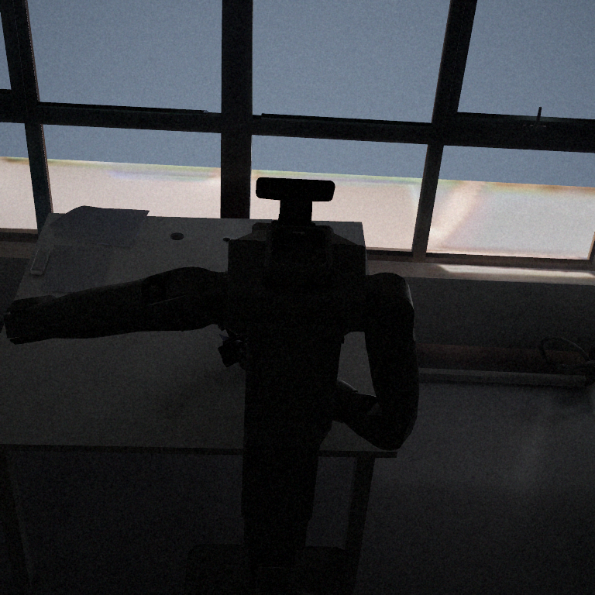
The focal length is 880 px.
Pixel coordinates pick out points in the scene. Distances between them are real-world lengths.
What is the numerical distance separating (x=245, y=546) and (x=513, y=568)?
114.0cm

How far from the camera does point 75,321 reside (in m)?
1.946

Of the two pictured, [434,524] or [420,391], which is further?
[420,391]

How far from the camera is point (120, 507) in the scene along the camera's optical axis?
10.231 feet

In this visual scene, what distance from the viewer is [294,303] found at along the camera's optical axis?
5.459 feet

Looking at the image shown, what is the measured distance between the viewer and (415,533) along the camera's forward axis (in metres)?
3.102

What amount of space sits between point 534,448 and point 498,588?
71.5cm

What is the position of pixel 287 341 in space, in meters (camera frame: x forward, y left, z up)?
(1.708, 0.020, -0.085)

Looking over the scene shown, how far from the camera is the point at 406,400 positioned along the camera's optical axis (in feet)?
6.833

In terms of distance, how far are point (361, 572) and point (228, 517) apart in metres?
0.507

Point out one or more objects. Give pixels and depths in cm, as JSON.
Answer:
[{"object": "single paper sheet", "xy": [62, 266], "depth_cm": 304.6}]

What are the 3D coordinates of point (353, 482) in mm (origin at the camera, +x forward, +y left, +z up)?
(2594, -166, -547)

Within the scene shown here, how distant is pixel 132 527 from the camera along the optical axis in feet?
9.995

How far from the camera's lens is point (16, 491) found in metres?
2.618

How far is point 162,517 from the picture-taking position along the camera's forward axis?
3.093 metres

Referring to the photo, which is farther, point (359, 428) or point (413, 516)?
point (413, 516)

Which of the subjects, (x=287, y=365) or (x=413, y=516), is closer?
(x=287, y=365)

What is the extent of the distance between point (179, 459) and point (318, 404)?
1.638 metres
